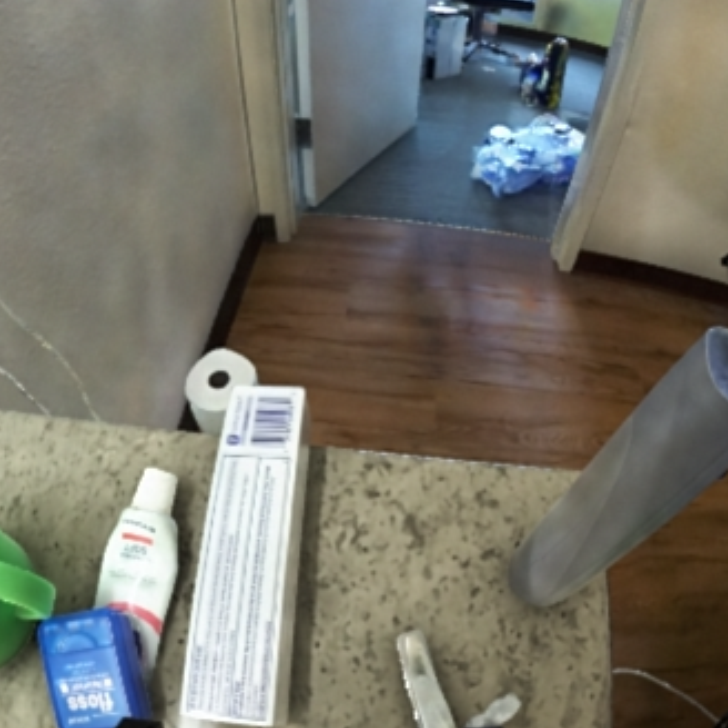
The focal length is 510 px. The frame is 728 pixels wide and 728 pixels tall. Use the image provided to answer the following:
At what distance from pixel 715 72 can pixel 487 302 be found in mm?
996

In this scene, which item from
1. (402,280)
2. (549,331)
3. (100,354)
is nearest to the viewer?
(100,354)

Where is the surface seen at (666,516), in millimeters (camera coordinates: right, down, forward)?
(82, 39, 118)

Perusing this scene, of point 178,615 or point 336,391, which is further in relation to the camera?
point 336,391

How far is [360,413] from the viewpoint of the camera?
4.174ft

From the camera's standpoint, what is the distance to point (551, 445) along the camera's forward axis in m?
1.232

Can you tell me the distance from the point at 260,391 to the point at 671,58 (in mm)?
1439

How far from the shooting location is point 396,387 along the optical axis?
4.354ft

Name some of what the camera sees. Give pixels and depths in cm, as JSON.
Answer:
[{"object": "small white tube", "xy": [149, 564], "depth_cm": 19.1}, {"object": "long white box", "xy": [271, 467], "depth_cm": 20.4}, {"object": "electric toothbrush", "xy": [711, 382], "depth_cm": 8.8}, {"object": "blue floss pack", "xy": [98, 666], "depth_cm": 15.4}]

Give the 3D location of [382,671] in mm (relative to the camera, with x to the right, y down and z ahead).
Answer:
(8, 122, 180)

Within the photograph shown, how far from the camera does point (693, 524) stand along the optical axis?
1.093 metres

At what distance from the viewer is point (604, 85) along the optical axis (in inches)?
47.47

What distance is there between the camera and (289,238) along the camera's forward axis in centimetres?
170.7

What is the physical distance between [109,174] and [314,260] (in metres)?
0.945

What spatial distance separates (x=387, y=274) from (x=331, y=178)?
1.513 ft

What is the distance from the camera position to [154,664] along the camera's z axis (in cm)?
17.2

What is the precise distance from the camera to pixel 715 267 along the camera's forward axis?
1.522 m

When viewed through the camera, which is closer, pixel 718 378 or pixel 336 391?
pixel 718 378
